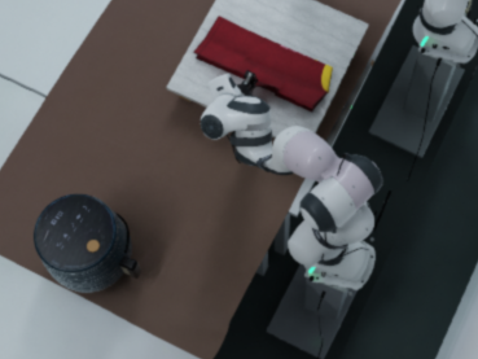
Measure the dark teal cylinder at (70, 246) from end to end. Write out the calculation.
Actual size ≈ 23.4 cm
Endpoints: (40, 257), (125, 229)
Apparent size = √((125 − 40)² + (257 − 229)²) = 89 px
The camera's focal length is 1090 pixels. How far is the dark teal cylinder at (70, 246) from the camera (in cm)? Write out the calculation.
Depth = focal length × actual size ÷ apparent size = 1090 × 23.4 ÷ 89 = 286.6 cm
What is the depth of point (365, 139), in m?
4.10
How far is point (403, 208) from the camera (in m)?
4.02
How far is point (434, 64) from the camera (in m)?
3.65
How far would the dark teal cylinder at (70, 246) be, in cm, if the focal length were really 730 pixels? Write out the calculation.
Depth = focal length × actual size ÷ apparent size = 730 × 23.4 ÷ 89 = 191.9 cm
